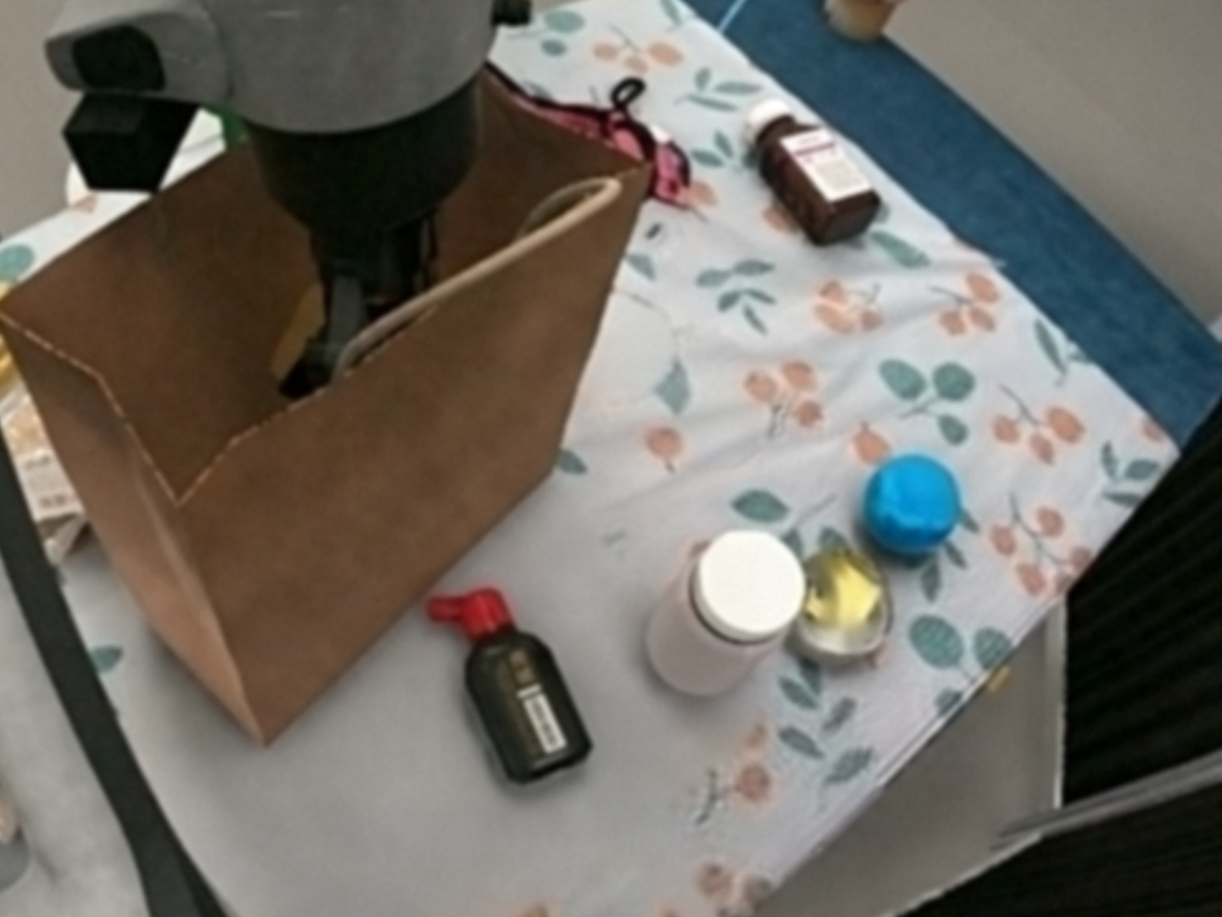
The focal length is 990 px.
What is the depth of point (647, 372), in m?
0.614
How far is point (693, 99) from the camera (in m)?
0.762
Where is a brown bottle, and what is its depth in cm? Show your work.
Location: (816, 203)
Opposite edges: (767, 126), (858, 235)
Apparent size = sqrt((858 - 767)**2 + (235 - 126)**2) = 142 px
Actual size ~ 10.4 cm
Depth = focal length * actual size / apparent size = 990 * 10.4 / 142 = 72.5 cm
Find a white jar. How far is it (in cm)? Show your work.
Location: (680, 635)
Opposite edges: (664, 599), (752, 670)
Apparent size = sqrt((752 - 664)**2 + (670 - 599)**2) = 113 px
Actual size ~ 5.5 cm
Depth = focal length * actual size / apparent size = 990 * 5.5 / 113 = 48.2 cm
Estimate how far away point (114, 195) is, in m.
0.605
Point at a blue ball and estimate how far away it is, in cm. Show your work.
Location: (907, 501)
Opposite edges: (912, 454), (912, 553)
Apparent size = 553 - 454 = 99 px
Actual size ~ 5.7 cm
Depth = focal length * actual size / apparent size = 990 * 5.7 / 99 = 57.0 cm
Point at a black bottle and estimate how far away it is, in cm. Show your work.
Location: (513, 708)
Opposite edges: (479, 724), (568, 685)
Apparent size = sqrt((568 - 479)**2 + (724 - 685)**2) = 97 px
Actual size ~ 4.8 cm
Depth = focal length * actual size / apparent size = 990 * 4.8 / 97 = 49.0 cm
